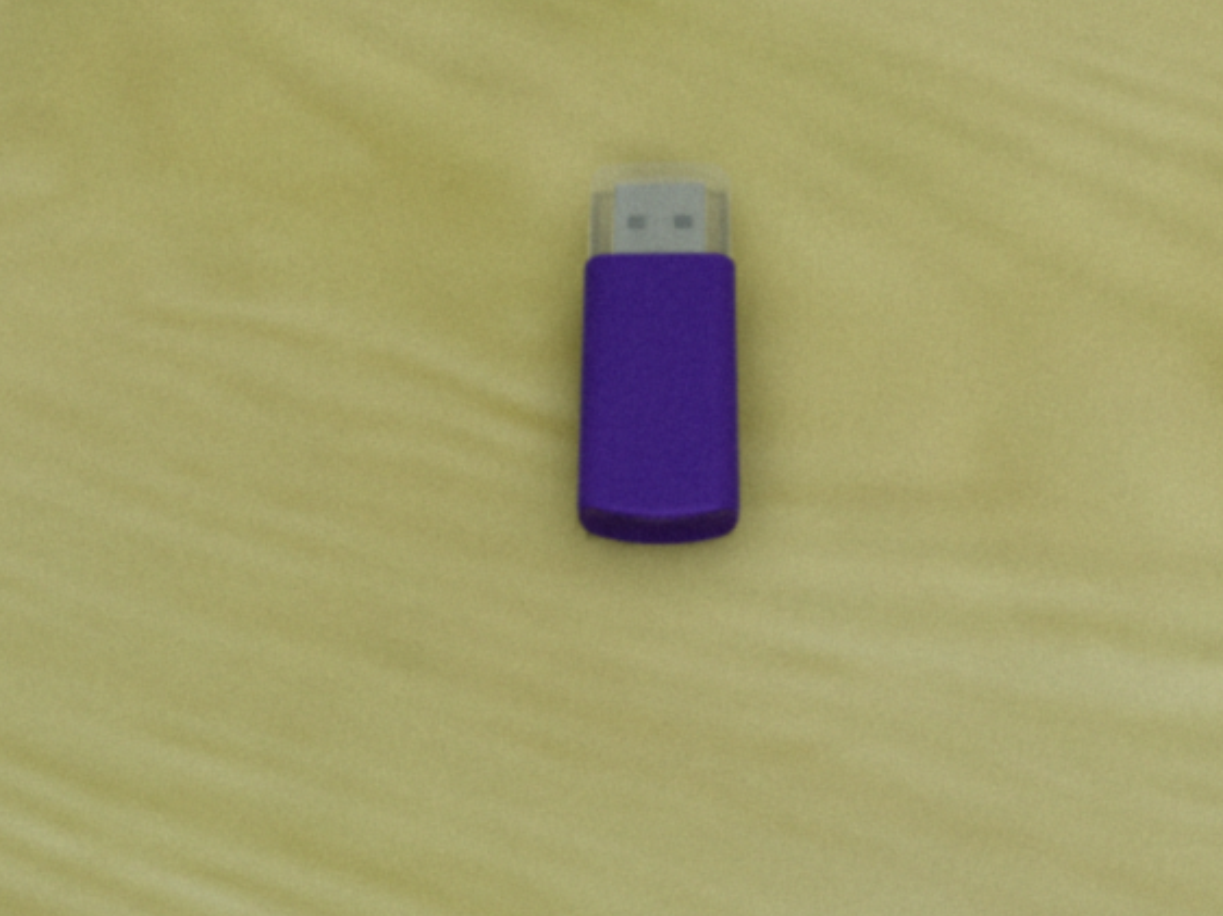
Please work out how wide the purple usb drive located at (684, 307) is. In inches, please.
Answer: 0.8 in
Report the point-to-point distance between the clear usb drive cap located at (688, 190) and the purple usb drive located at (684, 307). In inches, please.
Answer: 0.7 in
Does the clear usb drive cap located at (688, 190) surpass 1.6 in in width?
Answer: no
